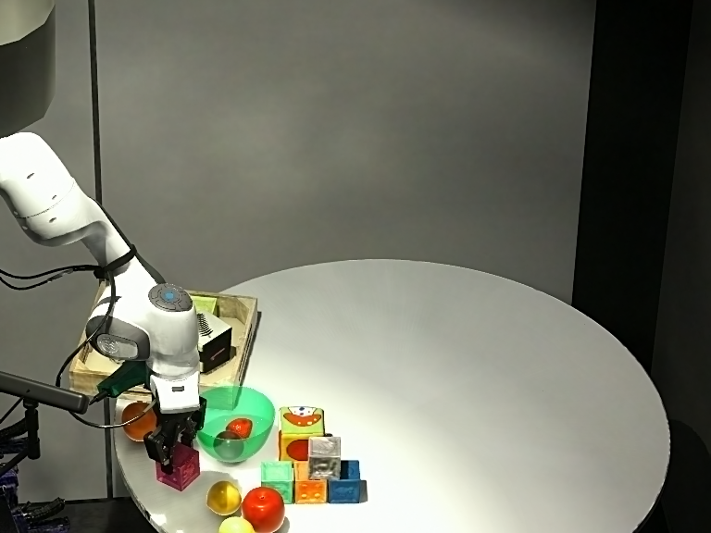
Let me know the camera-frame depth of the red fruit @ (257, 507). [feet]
13.8 ft

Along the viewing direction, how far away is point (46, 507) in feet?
14.1 ft

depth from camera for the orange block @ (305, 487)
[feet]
14.1 ft

